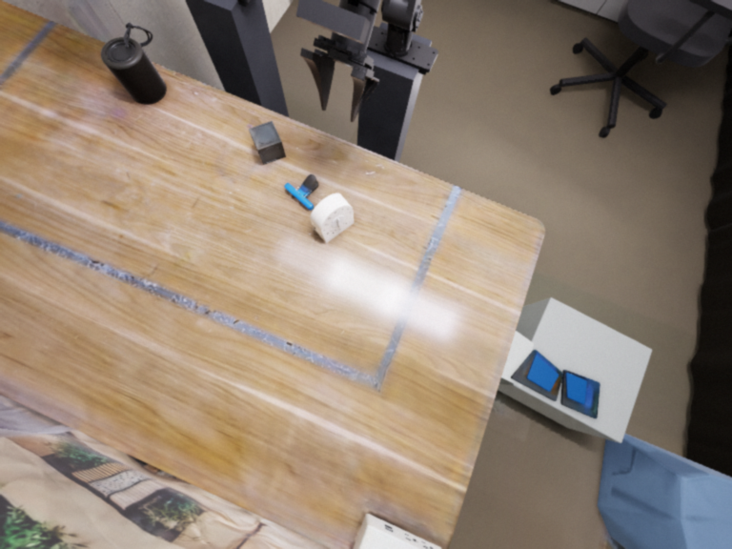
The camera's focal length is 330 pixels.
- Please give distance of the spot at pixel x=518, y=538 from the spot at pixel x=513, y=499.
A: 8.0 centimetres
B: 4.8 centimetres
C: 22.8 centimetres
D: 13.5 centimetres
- D: 13.5 centimetres
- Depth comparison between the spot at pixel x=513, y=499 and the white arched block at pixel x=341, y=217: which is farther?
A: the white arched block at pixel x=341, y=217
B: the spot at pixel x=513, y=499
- B: the spot at pixel x=513, y=499
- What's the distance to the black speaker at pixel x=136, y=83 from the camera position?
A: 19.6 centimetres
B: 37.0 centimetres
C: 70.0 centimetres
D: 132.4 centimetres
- C: 70.0 centimetres
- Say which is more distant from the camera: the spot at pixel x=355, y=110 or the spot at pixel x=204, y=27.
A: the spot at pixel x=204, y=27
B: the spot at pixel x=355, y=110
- A: the spot at pixel x=204, y=27
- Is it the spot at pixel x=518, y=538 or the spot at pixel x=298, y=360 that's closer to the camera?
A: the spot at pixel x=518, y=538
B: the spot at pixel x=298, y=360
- B: the spot at pixel x=298, y=360
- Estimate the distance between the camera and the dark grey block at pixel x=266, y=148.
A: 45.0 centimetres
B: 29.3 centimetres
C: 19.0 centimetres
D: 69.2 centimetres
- D: 69.2 centimetres
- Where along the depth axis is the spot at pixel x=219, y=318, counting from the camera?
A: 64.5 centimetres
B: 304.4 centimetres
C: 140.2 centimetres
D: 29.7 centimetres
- A: 64.5 centimetres
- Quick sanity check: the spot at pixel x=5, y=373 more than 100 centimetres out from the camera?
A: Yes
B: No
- B: No
